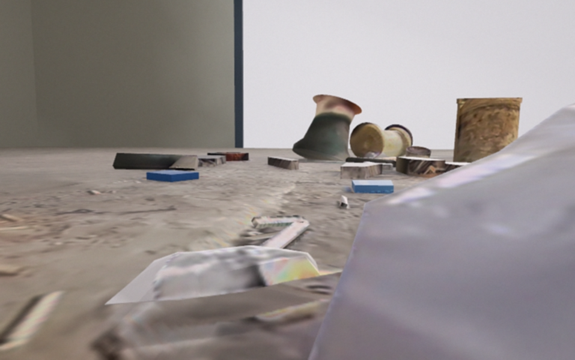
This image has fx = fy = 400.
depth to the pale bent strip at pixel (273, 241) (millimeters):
217
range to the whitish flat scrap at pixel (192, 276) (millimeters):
125
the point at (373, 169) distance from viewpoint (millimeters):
698
